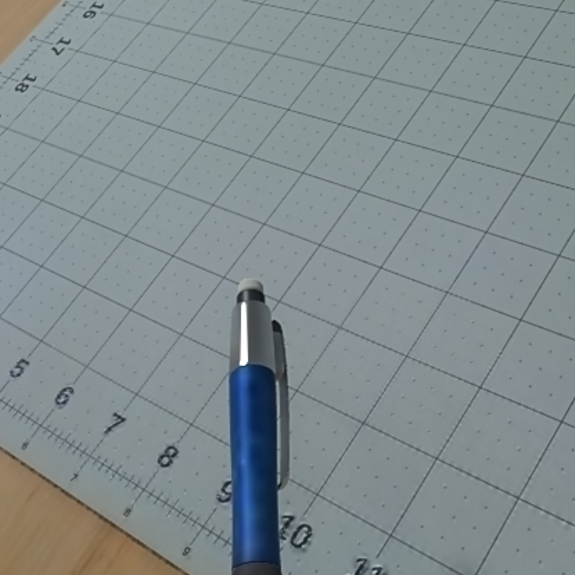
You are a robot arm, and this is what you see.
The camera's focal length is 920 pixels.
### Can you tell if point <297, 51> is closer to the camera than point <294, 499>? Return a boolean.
False

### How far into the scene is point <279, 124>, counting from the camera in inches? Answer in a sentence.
The distance from the camera to point <279, 124> is 14.1 in.

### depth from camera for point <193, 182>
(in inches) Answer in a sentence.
The distance between the lens and point <193, 182> is 14.0 in.

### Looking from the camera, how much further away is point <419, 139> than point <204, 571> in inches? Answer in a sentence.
How much farther point <419, 139> is than point <204, 571> from the camera: 2.7 in.

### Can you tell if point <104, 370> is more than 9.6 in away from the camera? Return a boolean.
True

